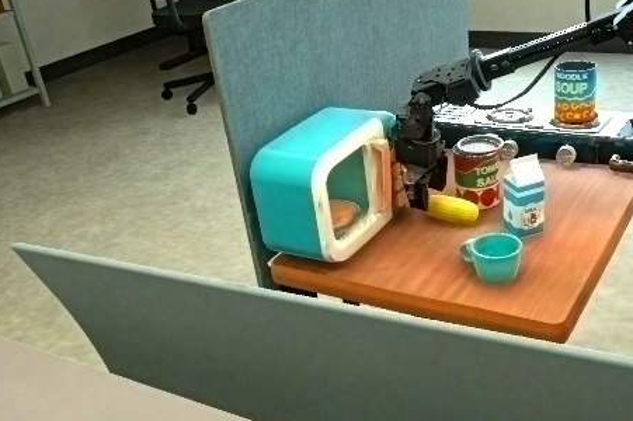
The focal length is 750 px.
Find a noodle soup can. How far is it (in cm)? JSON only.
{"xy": [574, 107], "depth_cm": 115.1}
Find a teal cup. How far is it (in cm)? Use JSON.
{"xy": [493, 263], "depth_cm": 85.5}
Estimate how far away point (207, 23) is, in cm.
82.7
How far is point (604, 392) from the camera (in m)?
0.605
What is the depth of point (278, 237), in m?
0.939
